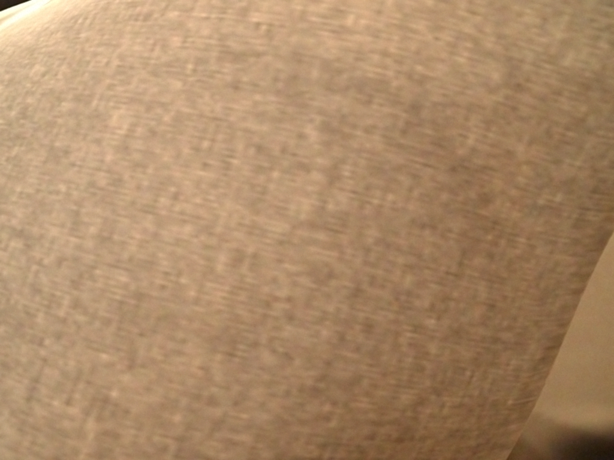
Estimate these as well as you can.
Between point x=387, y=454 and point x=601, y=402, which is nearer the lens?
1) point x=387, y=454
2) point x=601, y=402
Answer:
1
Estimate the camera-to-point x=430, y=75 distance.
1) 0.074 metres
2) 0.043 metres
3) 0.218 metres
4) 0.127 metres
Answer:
1
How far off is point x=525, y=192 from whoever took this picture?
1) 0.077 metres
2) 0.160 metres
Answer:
1
